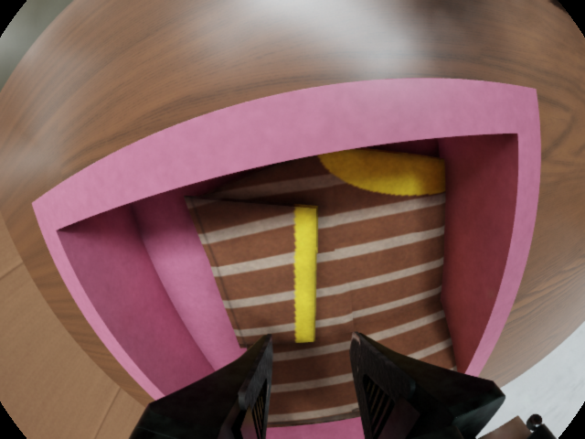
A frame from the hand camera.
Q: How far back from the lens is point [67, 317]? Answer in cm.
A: Point [67, 317] sits about 23.0 cm away.
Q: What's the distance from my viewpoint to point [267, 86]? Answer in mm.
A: 136 mm.
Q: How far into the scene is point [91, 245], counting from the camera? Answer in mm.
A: 115 mm.
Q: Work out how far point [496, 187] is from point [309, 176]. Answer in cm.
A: Approximately 10.8 cm.
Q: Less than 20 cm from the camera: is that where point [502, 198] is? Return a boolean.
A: True
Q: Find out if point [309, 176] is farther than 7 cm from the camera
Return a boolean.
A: True
